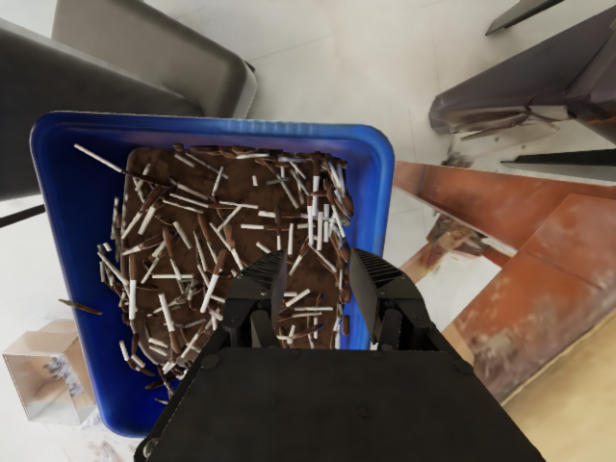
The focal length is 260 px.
Between the dark stool at (577, 67) and the brown white stick at (171, 333), the object deeper in the scene is the dark stool.
The distance from the dark stool at (577, 67) to point (264, 389) is 596 millimeters.
From the camera's viewpoint, the closer of point (123, 381) and point (97, 434) is point (123, 381).
The range from the camera to point (231, 8) is 781 millimeters.
In the depth comparison of point (301, 130) and point (264, 389), the closer one is point (264, 389).
Between point (228, 325) and point (211, 387), the nearer to the camera turns out to be point (211, 387).
